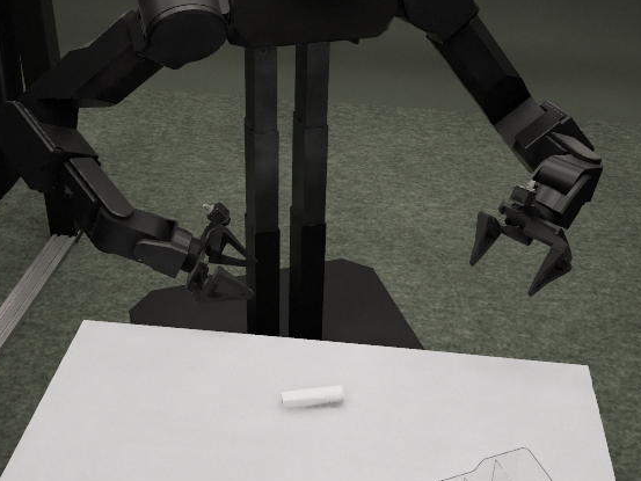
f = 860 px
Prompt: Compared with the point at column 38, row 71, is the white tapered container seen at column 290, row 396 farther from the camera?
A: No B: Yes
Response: A: No

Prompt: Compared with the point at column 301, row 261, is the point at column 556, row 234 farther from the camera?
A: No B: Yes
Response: A: No

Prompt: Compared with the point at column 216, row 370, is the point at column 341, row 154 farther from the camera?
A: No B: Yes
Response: B: Yes

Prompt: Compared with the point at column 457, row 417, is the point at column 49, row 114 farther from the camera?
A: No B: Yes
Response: B: Yes

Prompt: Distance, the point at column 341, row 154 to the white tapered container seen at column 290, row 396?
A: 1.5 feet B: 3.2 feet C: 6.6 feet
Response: C: 6.6 feet

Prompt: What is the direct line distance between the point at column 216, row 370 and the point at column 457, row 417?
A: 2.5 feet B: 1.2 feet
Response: B: 1.2 feet

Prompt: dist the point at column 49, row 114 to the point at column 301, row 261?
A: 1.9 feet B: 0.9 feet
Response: A: 1.9 feet

